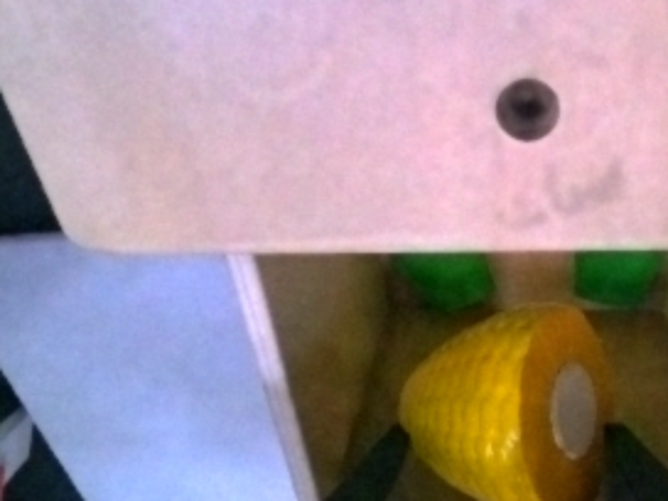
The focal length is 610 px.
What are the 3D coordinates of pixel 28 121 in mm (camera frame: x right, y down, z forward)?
(-40, -18, 102)

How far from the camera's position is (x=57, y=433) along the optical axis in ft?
1.026

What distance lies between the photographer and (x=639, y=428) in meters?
0.157

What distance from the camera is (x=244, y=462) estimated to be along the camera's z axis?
0.969 ft

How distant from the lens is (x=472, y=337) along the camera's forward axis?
0.105 metres

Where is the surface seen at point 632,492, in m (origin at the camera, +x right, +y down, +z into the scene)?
(0.047, 0.038, 0.088)

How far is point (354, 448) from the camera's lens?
0.176m

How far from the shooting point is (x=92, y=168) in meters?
0.103

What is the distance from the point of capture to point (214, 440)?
292mm

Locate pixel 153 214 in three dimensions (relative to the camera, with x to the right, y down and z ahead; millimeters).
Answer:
(-25, -5, 105)

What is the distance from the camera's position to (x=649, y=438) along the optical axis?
15.4 centimetres

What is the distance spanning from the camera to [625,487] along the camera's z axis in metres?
0.091
